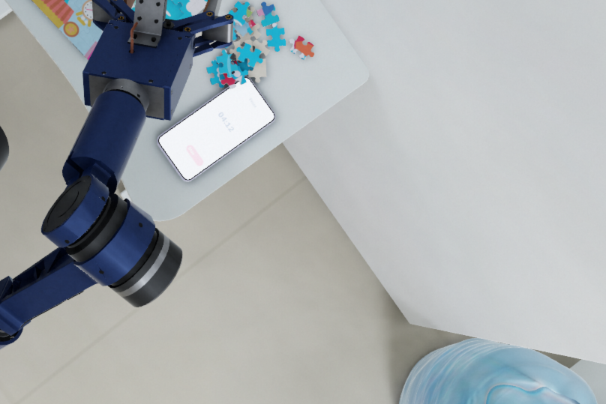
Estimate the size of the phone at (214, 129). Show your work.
Real size ≈ 17.0 cm
Edge pixels: (169, 162), (262, 95)
Size in the image = sqrt((262 - 169)^2 + (162 - 95)^2) = 115 px
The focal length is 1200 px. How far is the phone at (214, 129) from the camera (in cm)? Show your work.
Depth = focal length * real size / size in the image = 1200 * 17.0 / 115 = 177.4 cm
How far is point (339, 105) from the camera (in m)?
2.047
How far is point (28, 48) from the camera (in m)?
2.506
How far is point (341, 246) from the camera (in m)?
2.573
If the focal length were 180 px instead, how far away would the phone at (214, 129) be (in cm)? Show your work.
Depth = focal length * real size / size in the image = 180 * 17.0 / 115 = 26.6 cm
